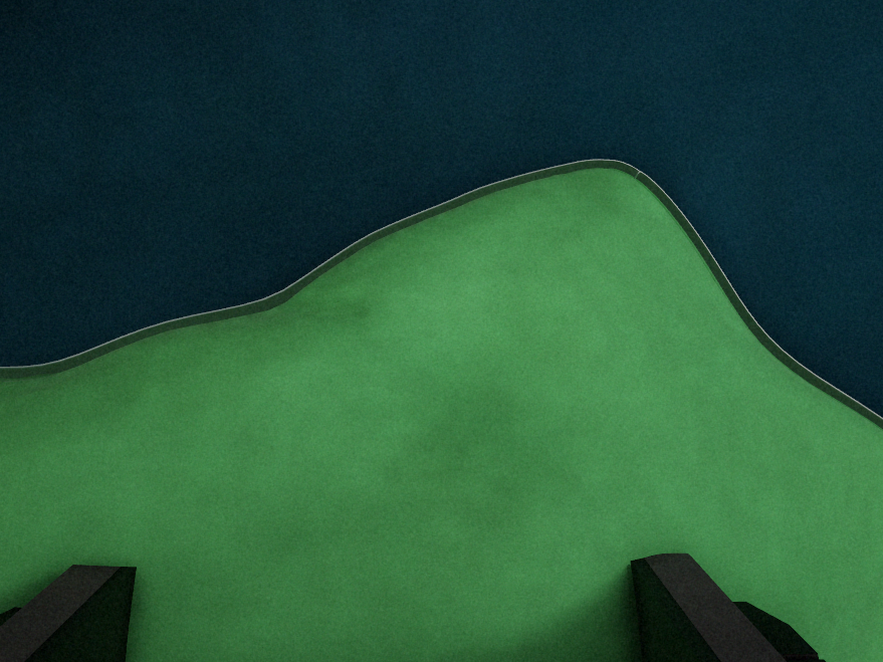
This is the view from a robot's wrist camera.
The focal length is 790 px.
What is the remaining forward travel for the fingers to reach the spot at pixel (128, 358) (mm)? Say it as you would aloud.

eighteen millimetres

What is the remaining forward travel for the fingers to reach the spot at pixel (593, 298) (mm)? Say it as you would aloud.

nineteen millimetres

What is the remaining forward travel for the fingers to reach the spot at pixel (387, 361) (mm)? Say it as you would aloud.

eleven millimetres

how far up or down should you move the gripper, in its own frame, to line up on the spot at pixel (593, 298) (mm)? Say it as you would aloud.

up: thirty-six millimetres

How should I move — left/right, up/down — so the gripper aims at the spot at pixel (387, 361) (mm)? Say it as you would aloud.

left: one millimetre / up: thirty millimetres

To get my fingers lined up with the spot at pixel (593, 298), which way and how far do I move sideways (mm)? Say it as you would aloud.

right: twenty-five millimetres

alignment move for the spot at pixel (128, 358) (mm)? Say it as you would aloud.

left: thirty-four millimetres / up: twenty-nine millimetres

